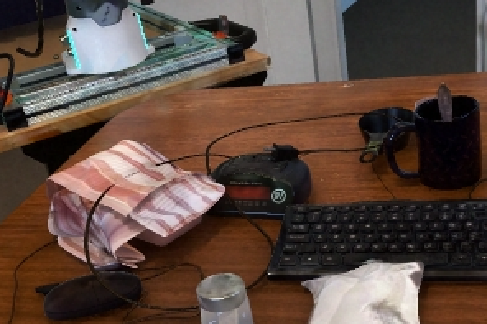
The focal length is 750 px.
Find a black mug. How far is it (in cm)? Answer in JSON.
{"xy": [438, 153], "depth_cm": 92.4}
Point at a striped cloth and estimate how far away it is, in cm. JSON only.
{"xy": [129, 204], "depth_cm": 88.0}
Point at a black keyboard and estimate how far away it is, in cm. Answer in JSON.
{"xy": [344, 242], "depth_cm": 84.4}
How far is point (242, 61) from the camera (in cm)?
160.2
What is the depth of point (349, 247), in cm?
83.0
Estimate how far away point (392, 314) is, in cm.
71.2
